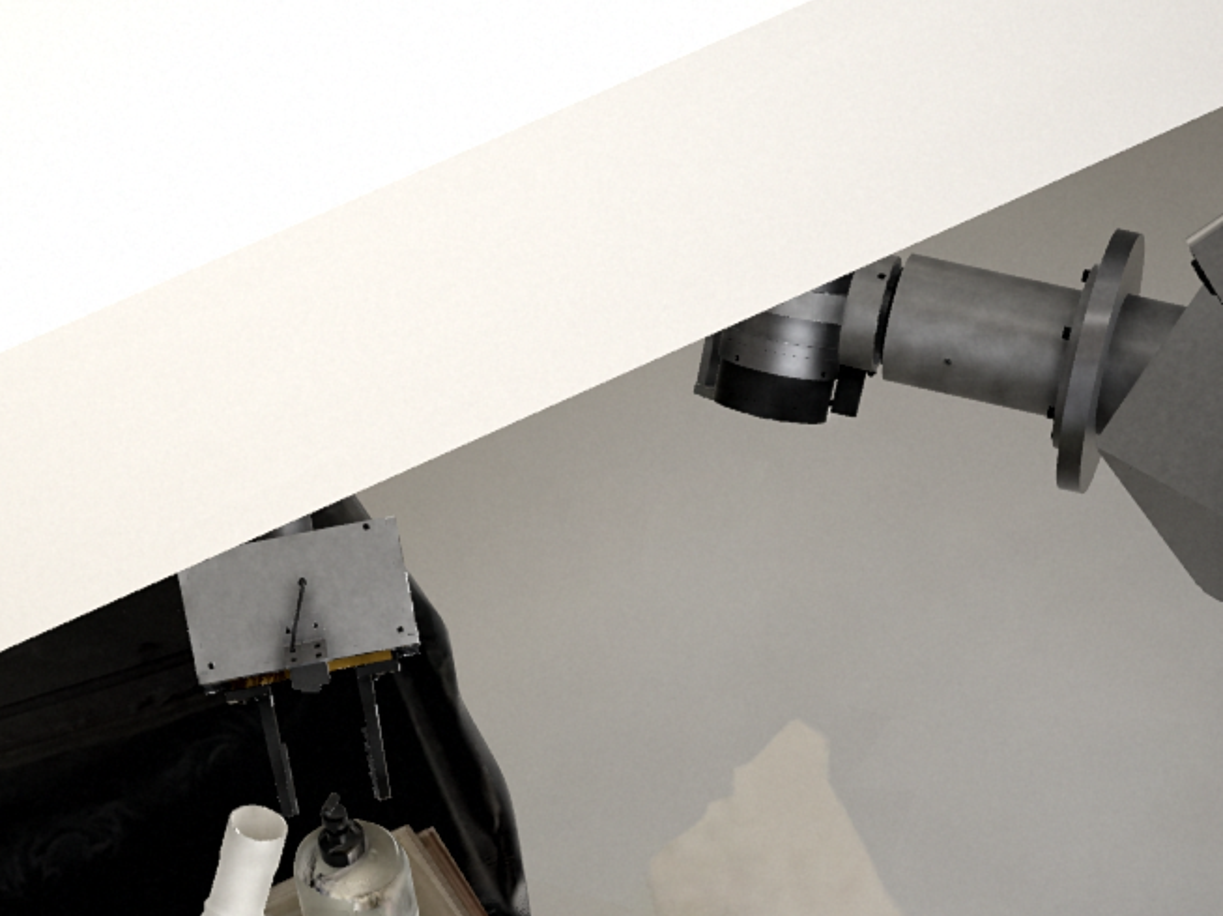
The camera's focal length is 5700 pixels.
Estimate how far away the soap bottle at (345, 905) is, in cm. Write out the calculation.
Actual span ≈ 7.5 cm
Opposite edges: (303, 915), (415, 891)
Span in the image = √((415 − 303)² + (915 − 891)²) = 115 px
Depth = focal length × actual span ÷ span in the image = 5700 × 7.5 ÷ 115 = 371.7 cm
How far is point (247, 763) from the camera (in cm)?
386.0
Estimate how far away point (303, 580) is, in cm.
361.8
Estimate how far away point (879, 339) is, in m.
3.57
